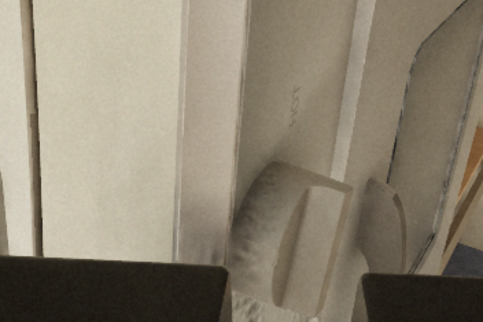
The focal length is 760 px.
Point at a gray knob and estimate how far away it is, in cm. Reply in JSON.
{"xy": [292, 207], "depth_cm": 19.6}
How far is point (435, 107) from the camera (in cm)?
40.2
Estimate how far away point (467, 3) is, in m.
0.374
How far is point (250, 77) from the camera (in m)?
0.181
